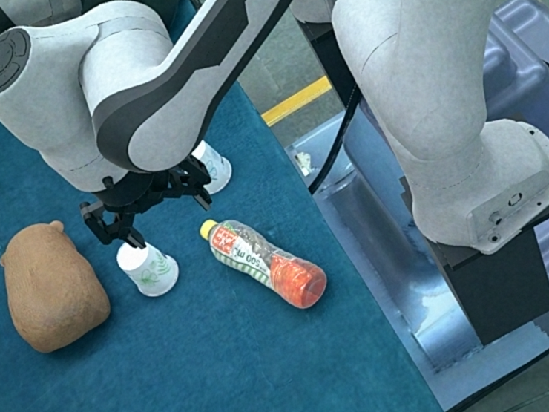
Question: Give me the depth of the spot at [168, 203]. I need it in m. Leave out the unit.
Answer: 1.52

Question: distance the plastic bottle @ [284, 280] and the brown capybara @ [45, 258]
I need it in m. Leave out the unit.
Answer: 0.38

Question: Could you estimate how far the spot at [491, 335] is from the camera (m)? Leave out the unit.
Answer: 1.53

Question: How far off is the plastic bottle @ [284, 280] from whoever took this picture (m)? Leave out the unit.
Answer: 1.30

